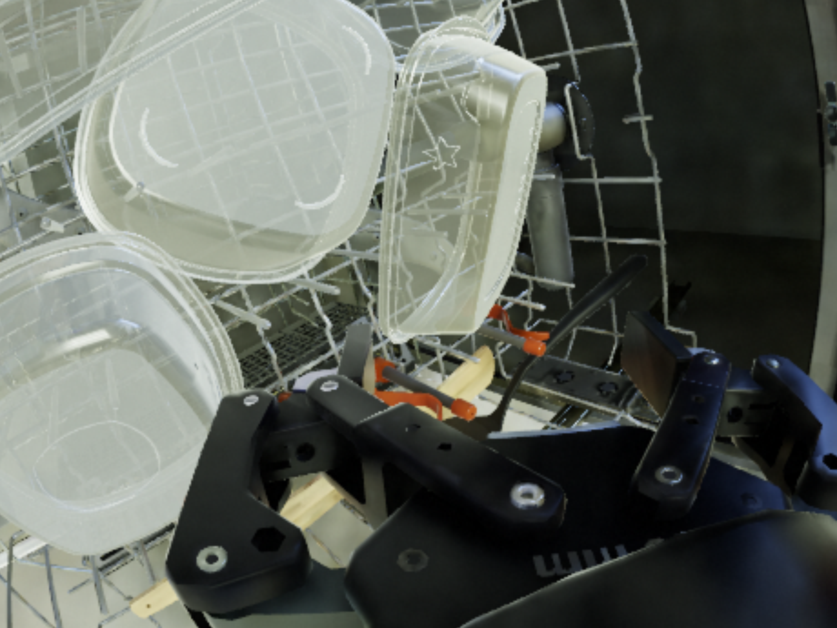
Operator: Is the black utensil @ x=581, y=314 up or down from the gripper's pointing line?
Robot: down
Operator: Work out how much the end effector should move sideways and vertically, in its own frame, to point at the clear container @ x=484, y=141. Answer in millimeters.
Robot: right 7, up 62
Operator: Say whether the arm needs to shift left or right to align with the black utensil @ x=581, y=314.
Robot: right
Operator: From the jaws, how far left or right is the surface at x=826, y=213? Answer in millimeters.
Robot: right 237
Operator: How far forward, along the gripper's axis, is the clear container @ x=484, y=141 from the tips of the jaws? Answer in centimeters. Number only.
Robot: 8.9
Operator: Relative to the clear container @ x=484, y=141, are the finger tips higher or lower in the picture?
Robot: lower
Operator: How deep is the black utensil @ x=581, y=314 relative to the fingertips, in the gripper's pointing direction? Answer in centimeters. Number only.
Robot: 21.1
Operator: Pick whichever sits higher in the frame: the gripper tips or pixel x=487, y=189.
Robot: pixel x=487, y=189
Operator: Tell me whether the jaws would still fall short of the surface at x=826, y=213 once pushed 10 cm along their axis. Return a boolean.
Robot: false
